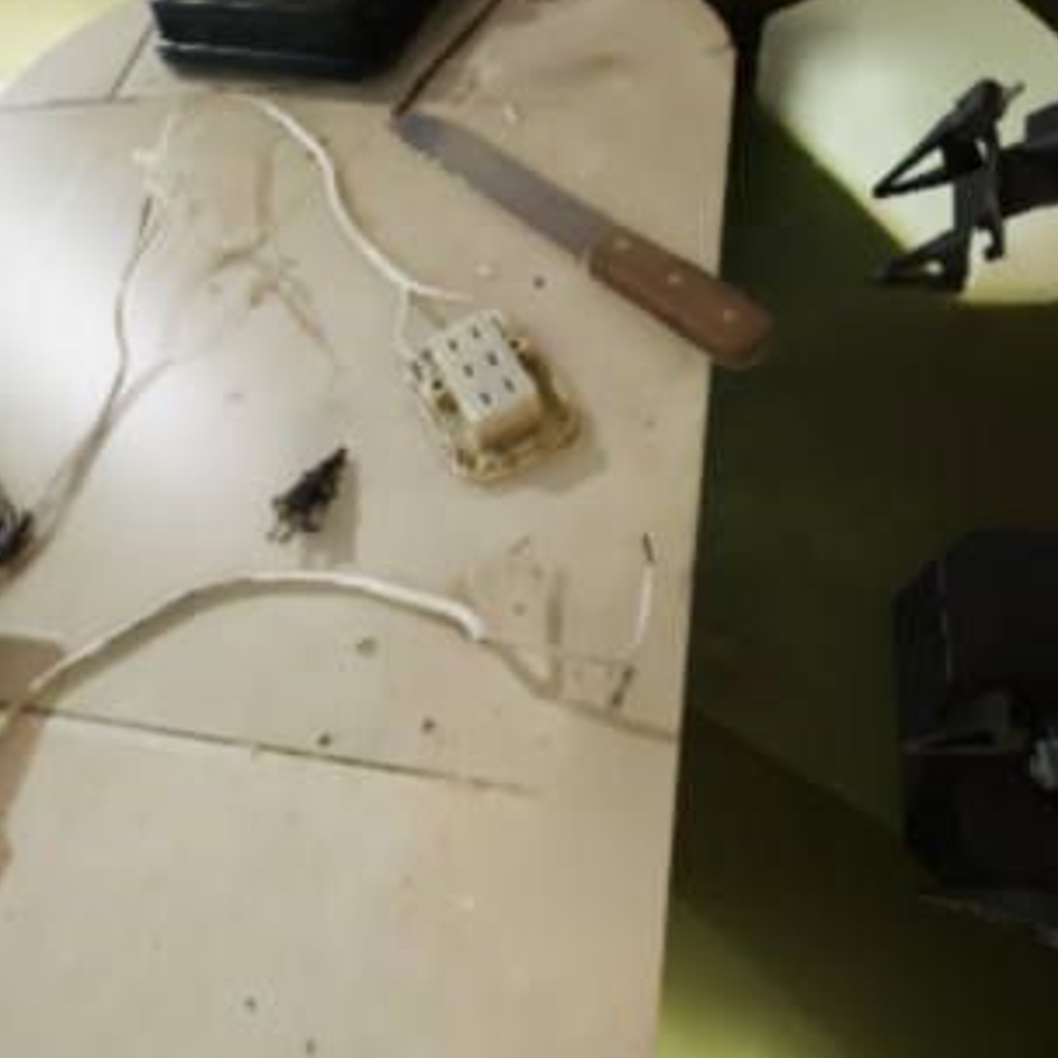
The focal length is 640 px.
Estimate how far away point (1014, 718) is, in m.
0.424
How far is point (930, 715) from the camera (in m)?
1.100
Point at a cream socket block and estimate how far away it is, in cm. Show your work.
Location: (509, 388)
Edge pixels: (454, 327), (531, 466)
Size in pixels = sqrt((531 - 454)^2 + (466 - 327)^2) = 159 px
True size ≈ 8.8 cm
Depth = focal length * true size / size in pixels = 640 * 8.8 / 159 = 35.4 cm
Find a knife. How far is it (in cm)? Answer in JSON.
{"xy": [645, 280], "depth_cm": 34.3}
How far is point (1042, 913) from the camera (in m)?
0.357
